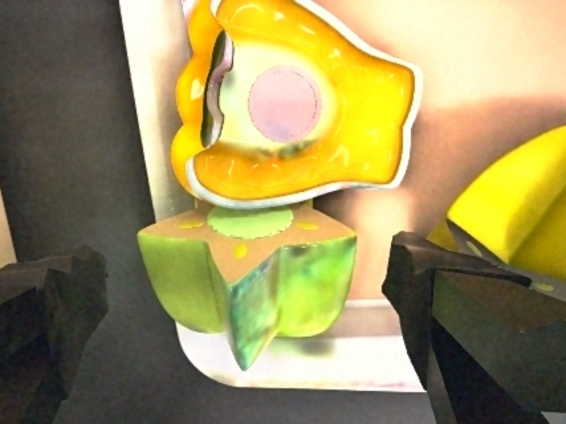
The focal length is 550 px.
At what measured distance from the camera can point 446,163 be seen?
0.145 metres

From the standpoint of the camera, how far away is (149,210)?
15.2 cm

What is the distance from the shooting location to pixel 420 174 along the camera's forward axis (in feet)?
0.479

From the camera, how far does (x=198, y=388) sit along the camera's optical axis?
6.37 inches

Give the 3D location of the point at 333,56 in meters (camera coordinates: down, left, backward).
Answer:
(-0.036, -0.012, -0.125)

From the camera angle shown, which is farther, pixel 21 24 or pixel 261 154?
pixel 21 24

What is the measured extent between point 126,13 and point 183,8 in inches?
0.62

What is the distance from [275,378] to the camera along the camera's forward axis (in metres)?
0.147

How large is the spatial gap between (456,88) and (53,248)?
11.9 centimetres

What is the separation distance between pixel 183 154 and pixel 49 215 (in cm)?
5.8

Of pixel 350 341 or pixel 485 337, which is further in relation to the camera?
pixel 350 341

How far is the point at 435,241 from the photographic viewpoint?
0.456 feet

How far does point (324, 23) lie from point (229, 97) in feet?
0.089

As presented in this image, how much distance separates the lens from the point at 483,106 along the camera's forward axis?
142 millimetres

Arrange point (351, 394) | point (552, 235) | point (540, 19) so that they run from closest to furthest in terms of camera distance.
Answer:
point (552, 235), point (540, 19), point (351, 394)

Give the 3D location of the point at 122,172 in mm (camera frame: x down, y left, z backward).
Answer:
(-11, 44, -151)

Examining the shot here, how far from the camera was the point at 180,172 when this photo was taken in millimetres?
118

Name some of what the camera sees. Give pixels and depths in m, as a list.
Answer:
- green toy food (292,248): 0.114 m
